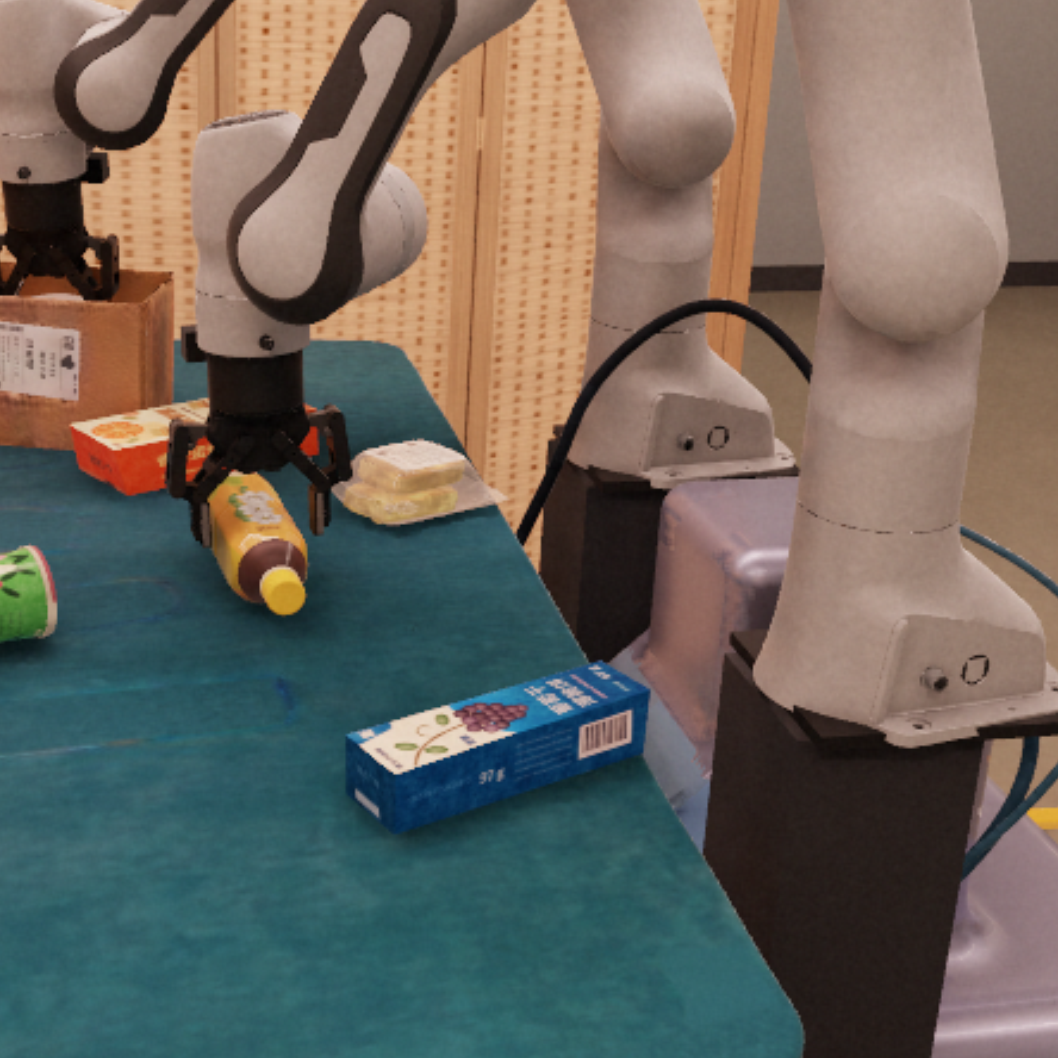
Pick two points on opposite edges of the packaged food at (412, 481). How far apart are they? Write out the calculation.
Real span: about 12.6 cm
Edges: (336, 496), (474, 469)
Apparent span = sqrt((474 - 336)^2 + (496 - 469)^2) = 141 px
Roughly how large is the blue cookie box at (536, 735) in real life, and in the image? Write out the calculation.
Real span: about 21.3 cm
Edges: (345, 791), (647, 703)
Apparent span = sqrt((647 - 345)^2 + (791 - 703)^2) = 315 px
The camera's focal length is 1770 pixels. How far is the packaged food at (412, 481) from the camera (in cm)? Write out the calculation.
Distance from the camera = focal length * real span / apparent span = 1770 * 12.6 / 141 = 158.2 cm
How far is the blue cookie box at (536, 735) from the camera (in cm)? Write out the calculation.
Distance from the camera = focal length * real span / apparent span = 1770 * 21.3 / 315 = 119.7 cm
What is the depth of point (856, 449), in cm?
117.9
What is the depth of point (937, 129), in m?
1.079
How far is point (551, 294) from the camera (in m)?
2.679
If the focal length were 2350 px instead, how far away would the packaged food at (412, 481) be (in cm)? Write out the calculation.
Distance from the camera = focal length * real span / apparent span = 2350 * 12.6 / 141 = 210.0 cm
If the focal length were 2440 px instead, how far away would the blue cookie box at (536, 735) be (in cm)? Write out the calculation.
Distance from the camera = focal length * real span / apparent span = 2440 * 21.3 / 315 = 165.0 cm
